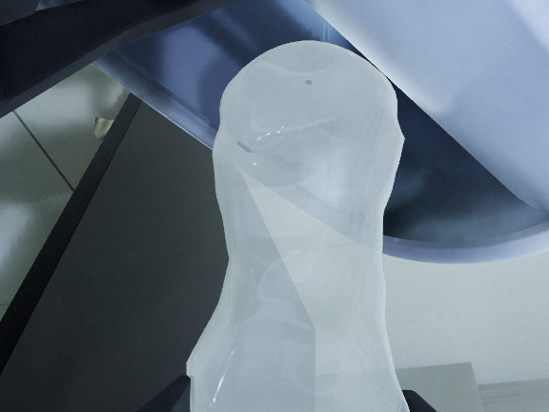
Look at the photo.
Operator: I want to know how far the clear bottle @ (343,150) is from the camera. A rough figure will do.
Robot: About 12 cm.
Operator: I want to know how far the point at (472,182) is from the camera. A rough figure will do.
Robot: About 17 cm.
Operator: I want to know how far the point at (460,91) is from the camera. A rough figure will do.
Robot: About 9 cm.
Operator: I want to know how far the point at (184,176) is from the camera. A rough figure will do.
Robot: About 35 cm.
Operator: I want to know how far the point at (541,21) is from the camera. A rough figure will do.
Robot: About 7 cm.
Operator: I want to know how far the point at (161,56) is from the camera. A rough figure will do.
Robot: About 18 cm.
